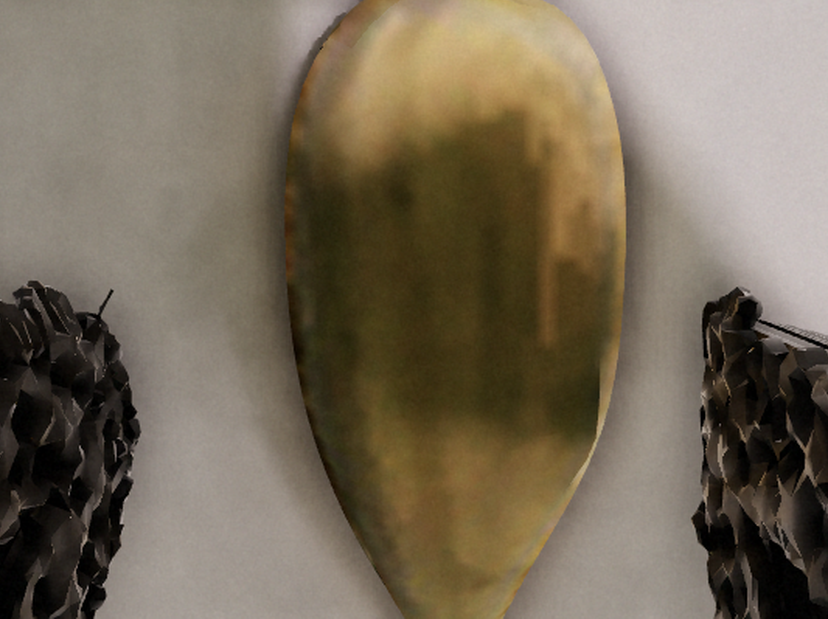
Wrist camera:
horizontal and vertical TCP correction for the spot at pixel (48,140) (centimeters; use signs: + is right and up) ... [-3.0, 1.8]
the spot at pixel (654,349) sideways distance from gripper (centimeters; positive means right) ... 2.2
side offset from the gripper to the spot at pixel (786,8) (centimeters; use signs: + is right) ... 3.0
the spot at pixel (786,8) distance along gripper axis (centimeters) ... 0.9
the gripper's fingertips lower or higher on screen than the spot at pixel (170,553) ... higher
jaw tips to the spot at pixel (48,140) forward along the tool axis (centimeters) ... 1.0
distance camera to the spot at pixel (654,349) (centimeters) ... 10.5
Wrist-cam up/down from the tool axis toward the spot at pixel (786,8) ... up
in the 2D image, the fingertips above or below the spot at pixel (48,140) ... below
